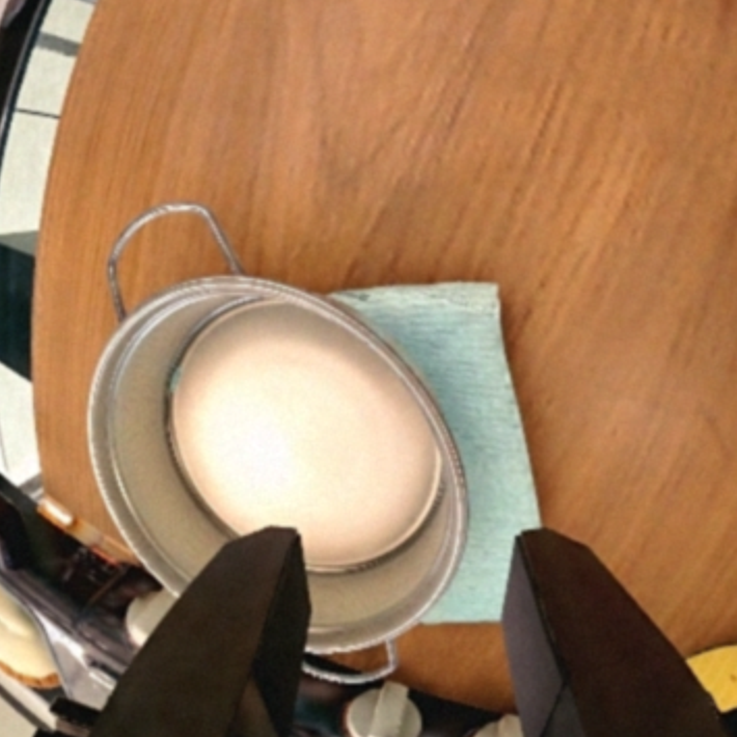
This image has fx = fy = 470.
Of pixel column 358, row 36 and pixel column 343, row 692, the one nearer the lens is pixel column 358, row 36.
Between pixel column 389, row 520 and the silver container @ column 295, row 428, the distance is 3.7 cm.
Relative to the camera, the silver container @ column 295, row 428 sits at a depth of 12.6 cm.
The picture puts pixel column 389, row 1 at a depth of 9.7 cm.
From the lens, pixel column 711, row 79 is about 8.0 cm away.
The distance from the camera to pixel column 420, row 160 is 10.7 cm.
In camera coordinates, pixel column 241, row 106 has a depth of 11.4 cm.
